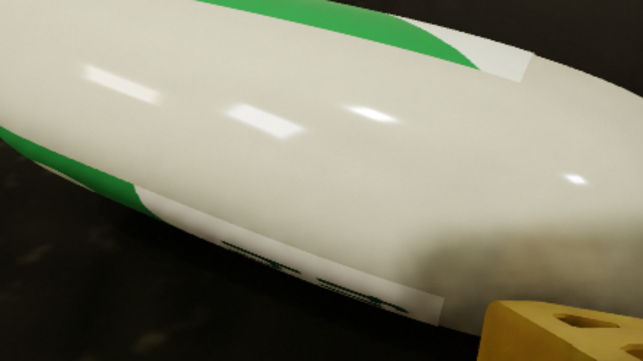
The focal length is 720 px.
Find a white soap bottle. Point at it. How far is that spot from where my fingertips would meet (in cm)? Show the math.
Where the fingertips would meet: pixel (192, 336), depth ≈ 9.4 cm
White soap bottle: pixel (305, 174), depth ≈ 9.7 cm
Ahead = object depth − fingertip depth = 9.7 − 9.4 = 0.3 cm
Right of the fingertips ≈ 1.5 cm
Down from the fingertips ≈ -2.1 cm
Total distance = √(ahead² + right² + down²) = √(0.3² + 1.5² + (-2.1)²) = 2.6 cm
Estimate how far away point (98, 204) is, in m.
0.17
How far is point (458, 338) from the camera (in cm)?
13.4
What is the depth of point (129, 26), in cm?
10.9
